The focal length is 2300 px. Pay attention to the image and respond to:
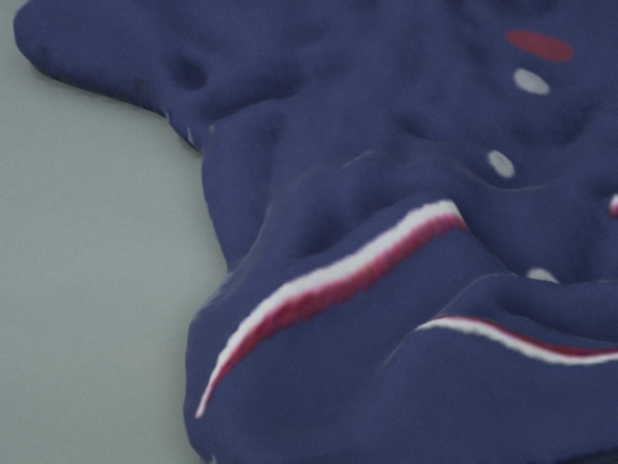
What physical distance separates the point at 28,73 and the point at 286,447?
9.29 inches

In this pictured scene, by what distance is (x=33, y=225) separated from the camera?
75.9cm

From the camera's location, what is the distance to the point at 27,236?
2.476 feet

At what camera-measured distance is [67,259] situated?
74.5 cm

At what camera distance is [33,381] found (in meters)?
0.700

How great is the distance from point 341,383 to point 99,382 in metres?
0.076

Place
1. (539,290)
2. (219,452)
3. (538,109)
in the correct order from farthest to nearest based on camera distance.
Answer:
(538,109) > (539,290) > (219,452)

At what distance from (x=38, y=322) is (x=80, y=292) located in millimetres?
19

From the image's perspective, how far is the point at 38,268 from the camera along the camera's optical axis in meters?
0.742

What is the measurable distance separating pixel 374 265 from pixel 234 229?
61mm

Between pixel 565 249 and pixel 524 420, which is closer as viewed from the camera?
pixel 524 420

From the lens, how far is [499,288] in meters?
0.687

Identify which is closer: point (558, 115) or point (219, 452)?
point (219, 452)

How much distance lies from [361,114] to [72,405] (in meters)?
0.143

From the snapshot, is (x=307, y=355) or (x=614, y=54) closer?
(x=307, y=355)

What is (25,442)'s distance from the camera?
2.229ft

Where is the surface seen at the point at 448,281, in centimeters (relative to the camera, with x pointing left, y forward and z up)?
(-4.3, 70.2, -1.5)

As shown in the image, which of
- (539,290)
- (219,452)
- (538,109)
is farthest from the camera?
(538,109)

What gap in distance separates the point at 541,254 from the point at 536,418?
7.4cm

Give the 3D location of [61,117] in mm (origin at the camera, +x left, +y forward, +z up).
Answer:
(87, 806, 40)

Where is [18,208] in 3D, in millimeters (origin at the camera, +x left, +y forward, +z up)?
(97, 767, 8)

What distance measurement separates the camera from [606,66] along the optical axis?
77.6 centimetres

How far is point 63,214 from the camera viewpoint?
76.4 cm
